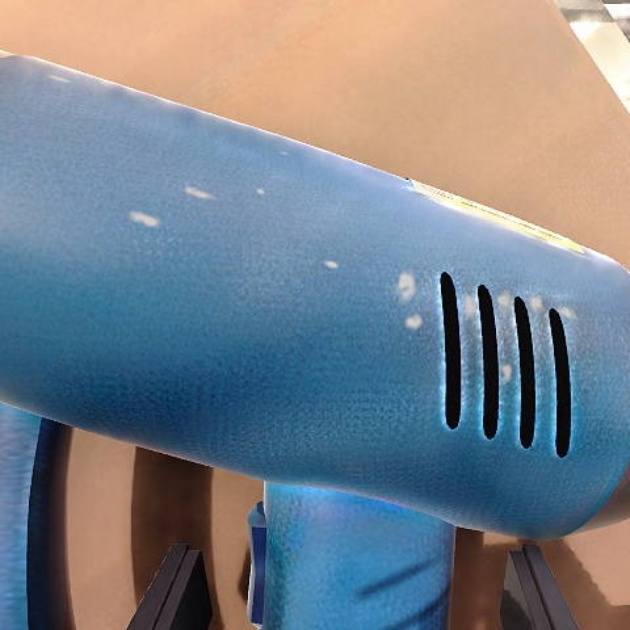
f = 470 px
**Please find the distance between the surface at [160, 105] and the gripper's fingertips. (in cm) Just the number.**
11.3

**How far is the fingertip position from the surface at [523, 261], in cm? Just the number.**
8.6

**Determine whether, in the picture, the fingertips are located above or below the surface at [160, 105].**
below

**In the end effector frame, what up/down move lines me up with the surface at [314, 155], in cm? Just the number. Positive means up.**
+9.8

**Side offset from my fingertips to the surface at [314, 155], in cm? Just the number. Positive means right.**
-0.8

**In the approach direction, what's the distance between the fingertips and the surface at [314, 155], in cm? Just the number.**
1.6

